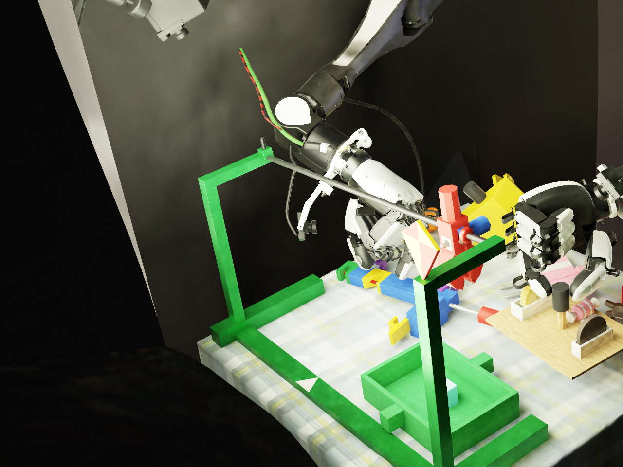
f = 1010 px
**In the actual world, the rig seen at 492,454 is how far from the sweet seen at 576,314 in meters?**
Around 0.23 meters.

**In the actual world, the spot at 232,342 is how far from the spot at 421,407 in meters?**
Around 0.31 meters.

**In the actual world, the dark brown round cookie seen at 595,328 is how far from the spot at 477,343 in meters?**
Around 0.18 meters.

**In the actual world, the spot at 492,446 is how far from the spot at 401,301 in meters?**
Around 0.35 meters.

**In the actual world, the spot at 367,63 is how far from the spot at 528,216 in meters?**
Around 0.38 meters.

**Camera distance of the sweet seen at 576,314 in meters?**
1.24 meters.

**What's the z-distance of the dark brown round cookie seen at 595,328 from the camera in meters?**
About 1.19 meters from the camera.

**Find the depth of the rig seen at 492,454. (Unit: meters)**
The rig seen at 492,454 sits about 1.11 meters away.

